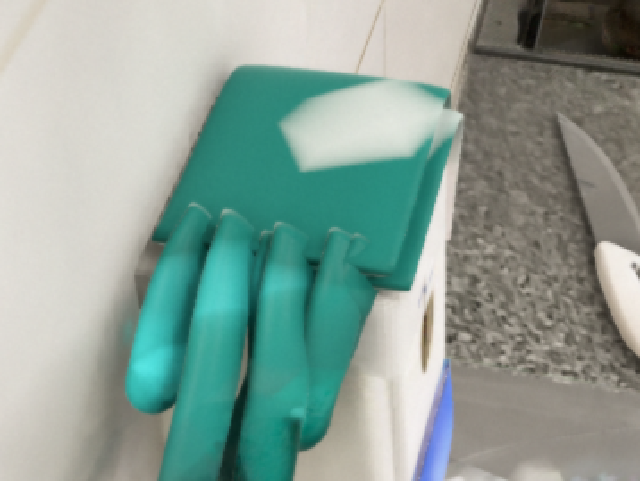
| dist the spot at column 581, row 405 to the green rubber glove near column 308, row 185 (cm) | 58.2 |
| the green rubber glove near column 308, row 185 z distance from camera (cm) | 49.5 |
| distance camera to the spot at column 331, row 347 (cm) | 46.4 |
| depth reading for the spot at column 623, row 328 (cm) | 106.4 |
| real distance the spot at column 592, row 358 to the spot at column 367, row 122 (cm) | 59.4 |
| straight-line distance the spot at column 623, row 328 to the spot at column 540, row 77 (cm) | 32.8 |
